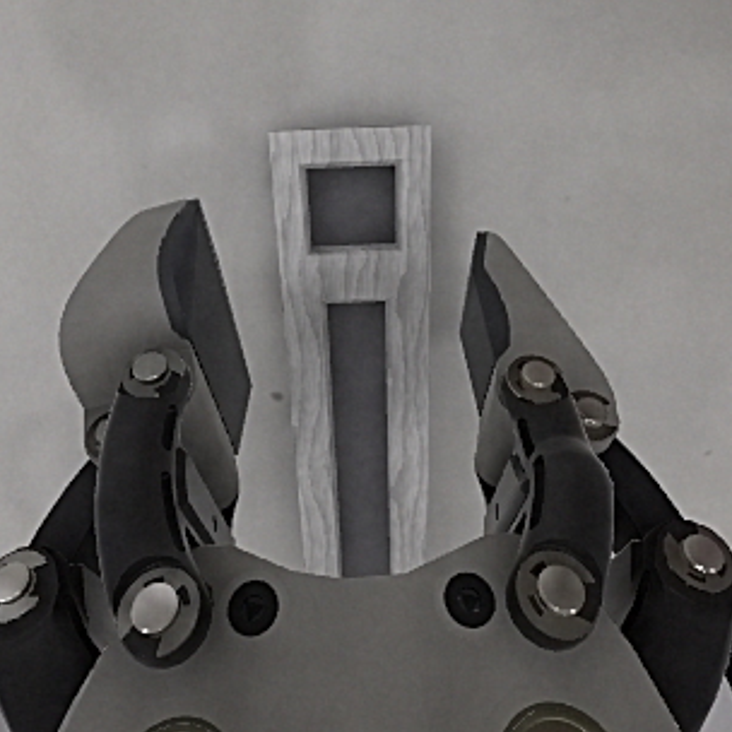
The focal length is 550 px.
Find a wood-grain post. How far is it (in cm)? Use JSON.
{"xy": [372, 335], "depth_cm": 16.4}
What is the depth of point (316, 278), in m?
0.154
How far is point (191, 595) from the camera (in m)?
0.062
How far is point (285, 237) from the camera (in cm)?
15.0
